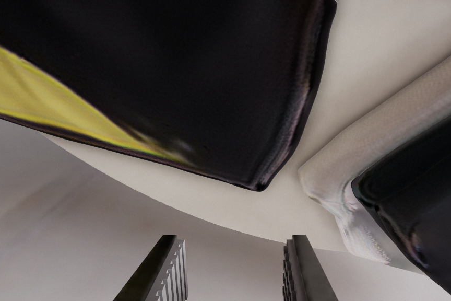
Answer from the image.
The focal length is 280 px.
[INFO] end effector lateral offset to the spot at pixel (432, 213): Right by 10.1 centimetres.
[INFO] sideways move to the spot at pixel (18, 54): Left by 12.3 centimetres.
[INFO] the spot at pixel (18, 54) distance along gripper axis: 8.0 centimetres.
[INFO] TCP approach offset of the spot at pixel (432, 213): 5.4 centimetres.
